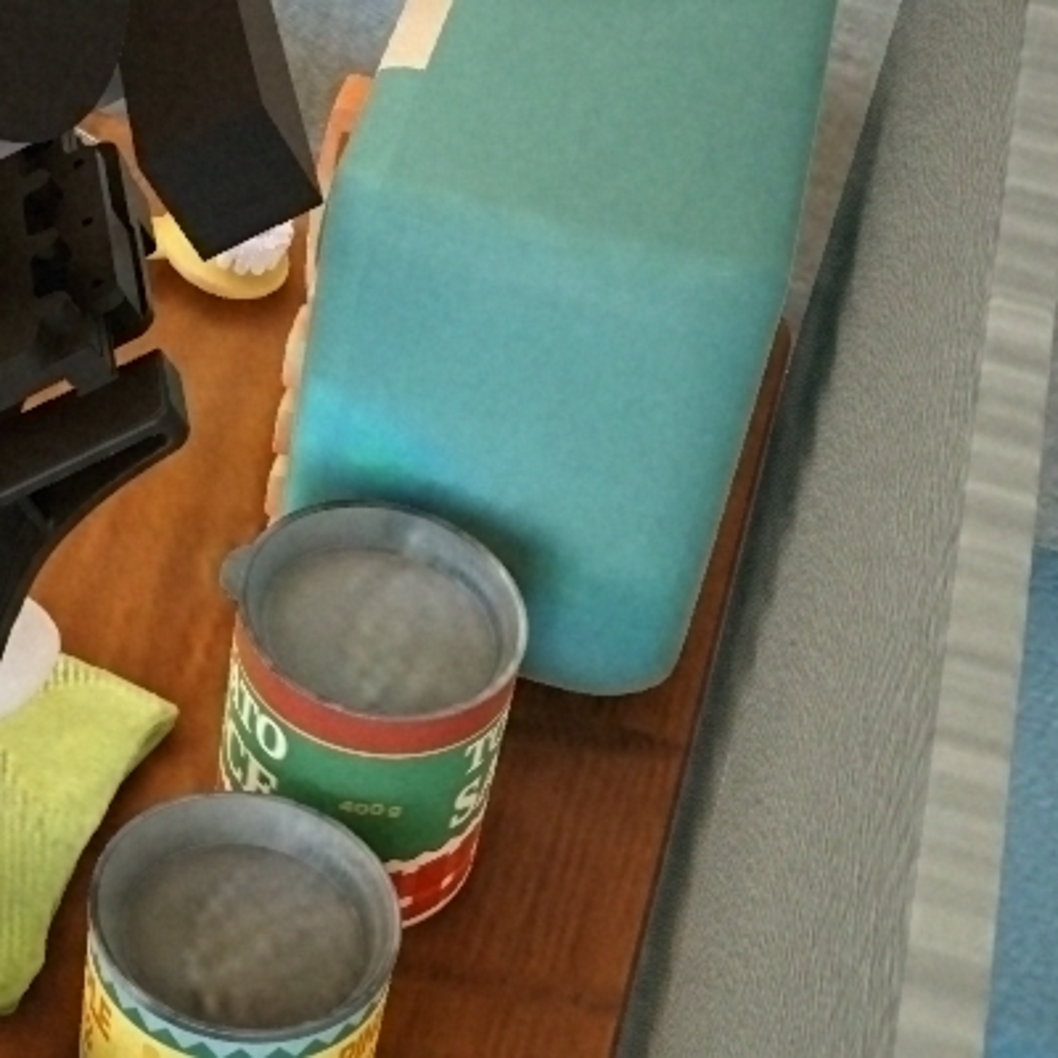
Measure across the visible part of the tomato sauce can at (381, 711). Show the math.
True span ≈ 6.4 cm
Opposite edges: (230, 674), (499, 741)
Span in the image = √((499 − 230)² + (741 − 674)²) = 277 px
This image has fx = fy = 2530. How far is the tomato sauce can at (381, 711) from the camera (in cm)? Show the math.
Depth = focal length × true span / span in the image = 2530 × 6.4 / 277 = 58.5 cm
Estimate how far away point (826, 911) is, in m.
0.31
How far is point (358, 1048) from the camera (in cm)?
55.1
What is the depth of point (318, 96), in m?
1.02
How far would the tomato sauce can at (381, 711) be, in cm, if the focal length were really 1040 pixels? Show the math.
Depth = focal length × true span / span in the image = 1040 × 6.4 / 277 = 24.0 cm
